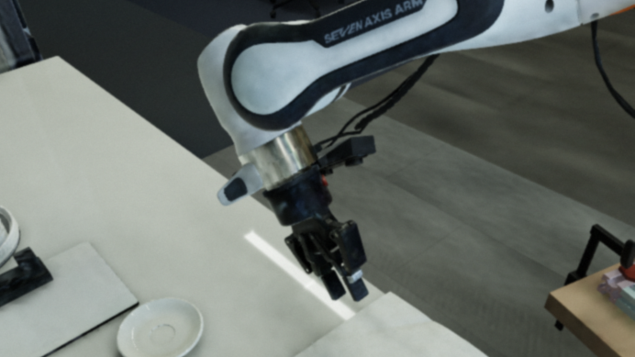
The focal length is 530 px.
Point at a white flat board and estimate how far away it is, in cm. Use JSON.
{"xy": [74, 291], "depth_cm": 83.4}
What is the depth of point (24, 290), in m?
0.83
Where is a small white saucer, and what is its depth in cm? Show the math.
Pixel: (154, 328)
Edges: (119, 352), (199, 312)
Size in the image = √((199 − 119)² + (352 − 312)²) = 89 px
Physical size ≈ 12.2 cm
Depth = focal length × physical size ÷ size in the image = 530 × 12.2 ÷ 89 = 72.7 cm
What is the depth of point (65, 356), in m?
0.75
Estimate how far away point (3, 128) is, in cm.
128.4
